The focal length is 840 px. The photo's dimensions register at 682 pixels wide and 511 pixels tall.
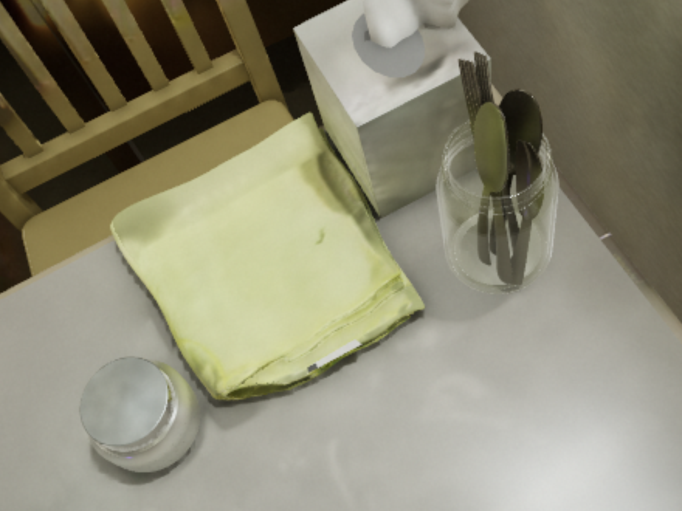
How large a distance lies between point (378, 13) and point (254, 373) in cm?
27.6

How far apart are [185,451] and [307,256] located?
0.175 meters

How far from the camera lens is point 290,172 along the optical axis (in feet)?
2.284

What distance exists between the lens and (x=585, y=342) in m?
0.617

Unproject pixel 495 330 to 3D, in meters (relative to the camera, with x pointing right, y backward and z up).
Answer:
(0.117, -0.633, -0.057)

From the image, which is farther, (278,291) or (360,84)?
(278,291)

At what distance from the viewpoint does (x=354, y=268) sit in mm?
646

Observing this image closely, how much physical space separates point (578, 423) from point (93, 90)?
3.541 ft

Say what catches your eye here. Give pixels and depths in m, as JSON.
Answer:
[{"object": "utensil", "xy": [465, 73], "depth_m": 0.545}, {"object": "silver round jar lid", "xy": [106, 409], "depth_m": 0.590}, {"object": "spoon", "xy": [492, 147], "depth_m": 0.551}, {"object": "clear glass jar", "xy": [515, 256], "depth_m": 0.585}, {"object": "chair", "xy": [72, 228], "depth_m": 1.127}, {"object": "yellow green cloth", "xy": [276, 225], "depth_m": 0.682}]

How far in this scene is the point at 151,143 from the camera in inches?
69.07

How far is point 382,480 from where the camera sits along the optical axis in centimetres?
59.6

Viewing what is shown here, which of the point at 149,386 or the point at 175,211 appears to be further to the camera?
the point at 175,211

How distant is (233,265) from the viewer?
66.9 centimetres

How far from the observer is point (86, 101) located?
4.595ft

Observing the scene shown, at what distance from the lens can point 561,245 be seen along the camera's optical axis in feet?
2.153

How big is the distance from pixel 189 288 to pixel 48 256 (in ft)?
1.738

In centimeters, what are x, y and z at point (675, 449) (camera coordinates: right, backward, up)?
(22.9, -57.1, -13.3)

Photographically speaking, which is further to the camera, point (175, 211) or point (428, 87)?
point (175, 211)
